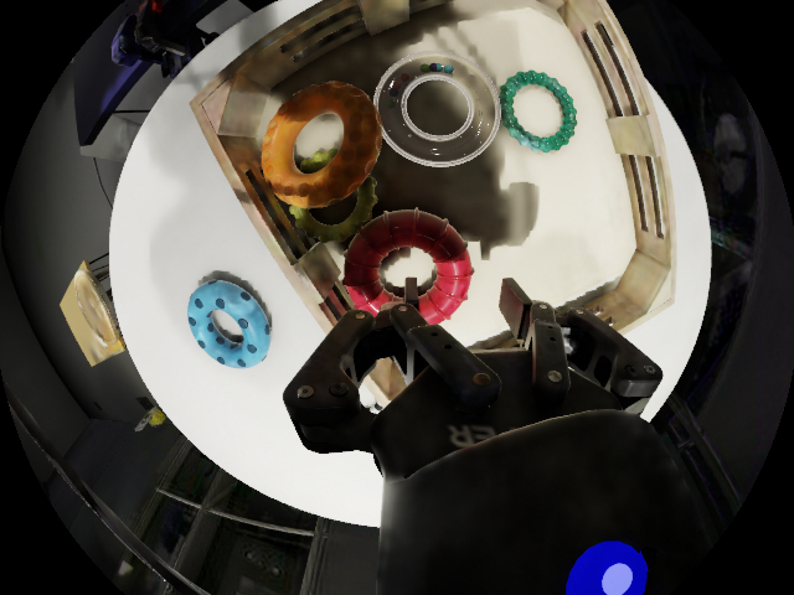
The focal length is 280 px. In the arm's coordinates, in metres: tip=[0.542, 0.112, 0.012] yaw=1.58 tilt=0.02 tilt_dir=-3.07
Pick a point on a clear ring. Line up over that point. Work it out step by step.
Clear ring: pixel (403, 81)
Going straight down, the gripper lands at: (455, 274)
Gap right in the picture ≈ -0.033 m
Gap up in the picture ≈ 0.130 m
Picture right, in the arm's axes = (cos(yaw), sin(yaw)) = (cos(1.58), sin(1.58)) = (-0.009, 1.000)
Picture up, in the arm's axes = (-sin(yaw), cos(yaw)) = (-1.000, -0.009)
Move = gap right × picture right + gap up × picture up = -0.033 × (-0.009, 1.000) + 0.130 × (-1.000, -0.009) = (-0.130, -0.034) m
Goal = tip + move = (0.542, 0.112) + (-0.130, -0.034) = (0.412, 0.078) m
Distance to move = √((-0.130)² + (-0.034)²) = 0.134 m
Lined up to begin with (within 0.02 m)? 0.134 ≥ 0.02, so no
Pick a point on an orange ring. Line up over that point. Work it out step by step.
Orange ring: pixel (357, 135)
Going straight down, the gripper lands at: (455, 274)
Gap right in the picture ≈ -0.059 m
Gap up in the picture ≈ 0.092 m
Picture right, in the arm's axes = (cos(yaw), sin(yaw)) = (cos(1.58), sin(1.58)) = (-0.009, 1.000)
Picture up, in the arm's axes = (-sin(yaw), cos(yaw)) = (-1.000, -0.009)
Move = gap right × picture right + gap up × picture up = -0.059 × (-0.009, 1.000) + 0.092 × (-1.000, -0.009) = (-0.091, -0.060) m
Goal = tip + move = (0.542, 0.112) + (-0.091, -0.060) = (0.451, 0.052) m
Distance to move = √((-0.091)² + (-0.060)²) = 0.109 m
Lined up to begin with (within 0.02 m)? 0.109 ≥ 0.02, so no
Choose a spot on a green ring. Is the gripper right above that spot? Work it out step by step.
Green ring: pixel (527, 140)
Going straight down, the gripper lands at: (455, 274)
Gap right in the picture ≈ 0.053 m
Gap up in the picture ≈ 0.096 m
Picture right, in the arm's axes = (cos(yaw), sin(yaw)) = (cos(1.58), sin(1.58)) = (-0.009, 1.000)
Picture up, in the arm's axes = (-sin(yaw), cos(yaw)) = (-1.000, -0.009)
Move = gap right × picture right + gap up × picture up = 0.053 × (-0.009, 1.000) + 0.096 × (-1.000, -0.009) = (-0.096, 0.052) m
Goal = tip + move = (0.542, 0.112) + (-0.096, 0.052) = (0.446, 0.164) m
Distance to move = √((-0.096)² + 0.052²) = 0.109 m
Lined up (within 0.02 m)? 0.109 ≥ 0.02, so no
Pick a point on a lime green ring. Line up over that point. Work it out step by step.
Lime green ring: pixel (370, 200)
Going straight down, the gripper lands at: (455, 274)
Gap right in the picture ≈ -0.057 m
Gap up in the picture ≈ 0.052 m
Picture right, in the arm's axes = (cos(yaw), sin(yaw)) = (cos(1.58), sin(1.58)) = (-0.009, 1.000)
Picture up, in the arm's axes = (-sin(yaw), cos(yaw)) = (-1.000, -0.009)
Move = gap right × picture right + gap up × picture up = -0.057 × (-0.009, 1.000) + 0.052 × (-1.000, -0.009) = (-0.051, -0.057) m
Goal = tip + move = (0.542, 0.112) + (-0.051, -0.057) = (0.491, 0.055) m
Distance to move = √((-0.051)² + (-0.057)²) = 0.076 m
Lined up to begin with (within 0.02 m)? 0.076 ≥ 0.02, so no
